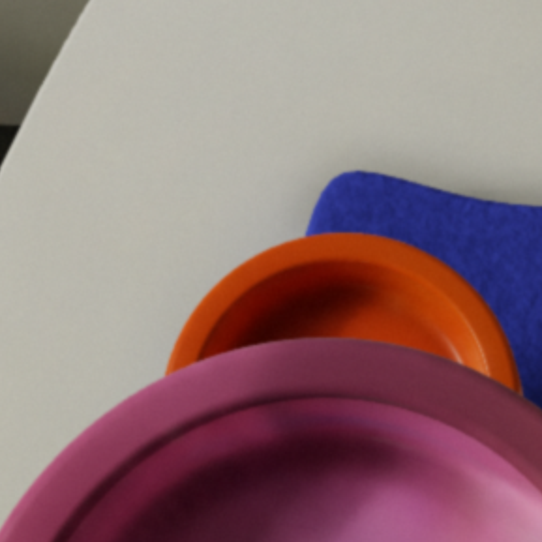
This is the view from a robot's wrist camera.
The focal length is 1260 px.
depth reading for pixel (x=464, y=40): 0.270 meters
farther from lens, pixel (x=224, y=527) or pixel (x=94, y=336): Pixel (x=94, y=336)
camera-nearest of pixel (x=447, y=466) and pixel (x=4, y=255): Pixel (x=447, y=466)
